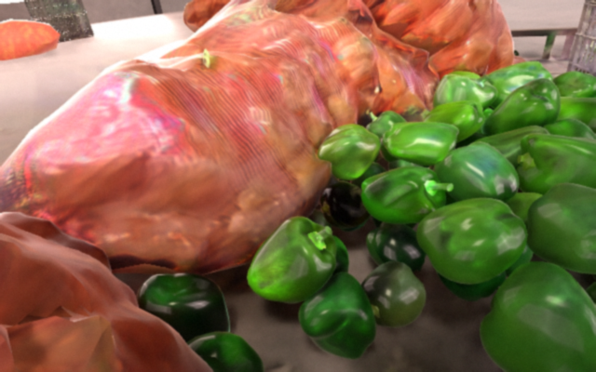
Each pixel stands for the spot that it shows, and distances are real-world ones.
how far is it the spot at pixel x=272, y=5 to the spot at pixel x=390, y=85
Estimated: 26.0 cm.
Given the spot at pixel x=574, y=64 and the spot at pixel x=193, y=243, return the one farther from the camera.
My answer is the spot at pixel x=574, y=64.
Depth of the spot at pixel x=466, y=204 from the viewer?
36.0 cm from the camera.
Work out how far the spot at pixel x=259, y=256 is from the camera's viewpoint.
Around 40.8 cm.
